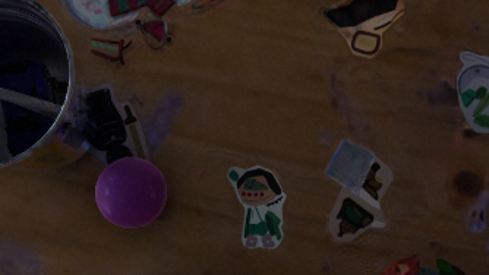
What gripper opening do I need for the purple ball at pixel [138, 189], in m?
approx. 0.048 m

What depth would a depth sensor at the camera report for the purple ball at pixel [138, 189], in m?
approx. 0.306 m

